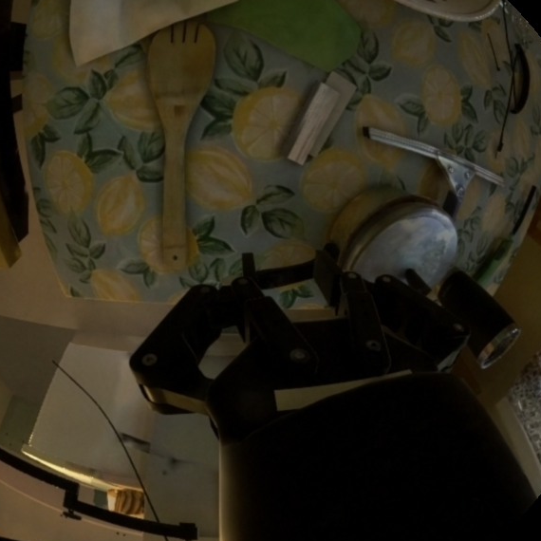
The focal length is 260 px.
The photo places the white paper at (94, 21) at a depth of 117 millimeters.
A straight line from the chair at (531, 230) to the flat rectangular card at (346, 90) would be 688 millimeters long.
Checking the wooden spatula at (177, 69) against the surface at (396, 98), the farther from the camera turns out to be the surface at (396, 98).
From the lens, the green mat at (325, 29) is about 168 millimeters away.
